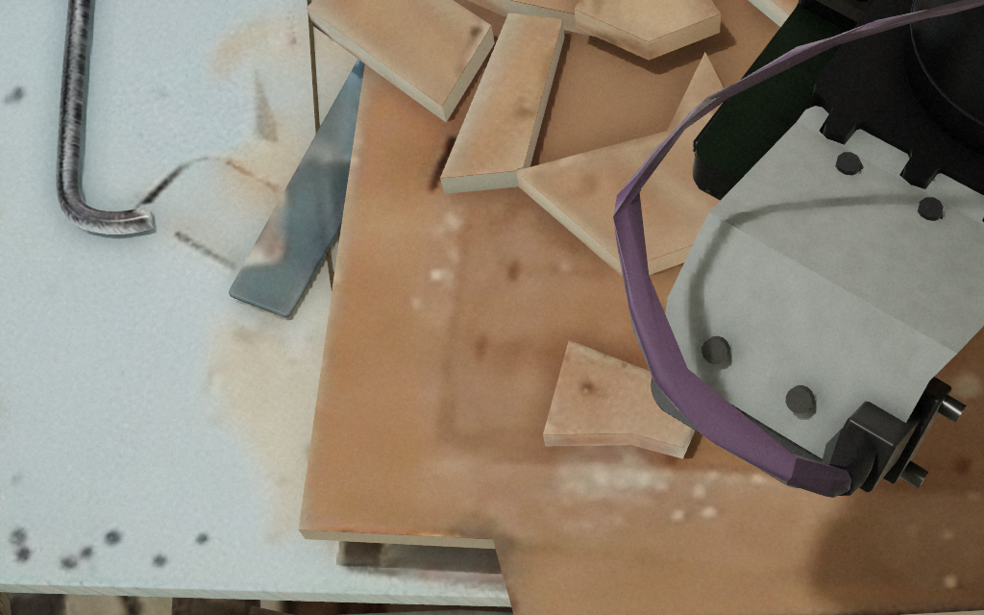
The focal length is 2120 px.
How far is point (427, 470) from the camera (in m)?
0.631
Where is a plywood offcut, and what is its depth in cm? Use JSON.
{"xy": [493, 123], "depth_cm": 65.2}
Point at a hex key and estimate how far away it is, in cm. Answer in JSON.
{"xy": [87, 213], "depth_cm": 70.8}
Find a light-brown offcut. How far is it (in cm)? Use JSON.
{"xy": [616, 388], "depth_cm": 62.1}
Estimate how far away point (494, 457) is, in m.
0.630
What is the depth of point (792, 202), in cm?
44.2
